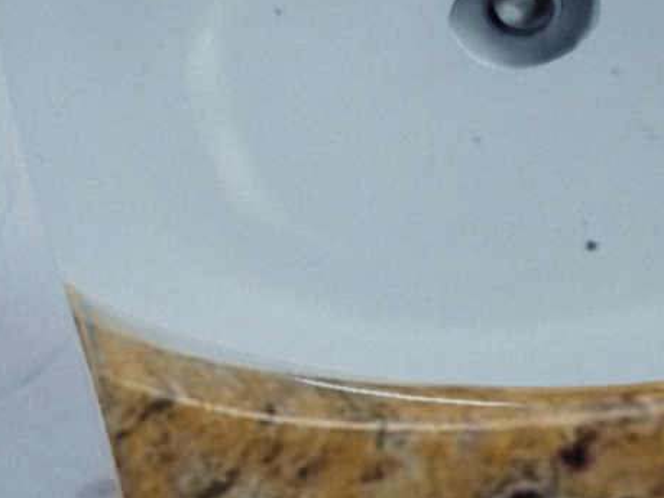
Going by depth from the camera, is the point at x=91, y=119 the nearer one relative to the point at x=554, y=103? Write 1 for yes and 0 for no.
=> 1
Quick one: depth of the point at x=518, y=196? Round it.
=> 33 centimeters
Figure out whether the point at x=154, y=162 or the point at x=405, y=97 is nearer the camera.
=> the point at x=154, y=162
Estimate the distance that separates the point at x=91, y=119 and the point at x=55, y=29. Round it.
=> 3 centimeters
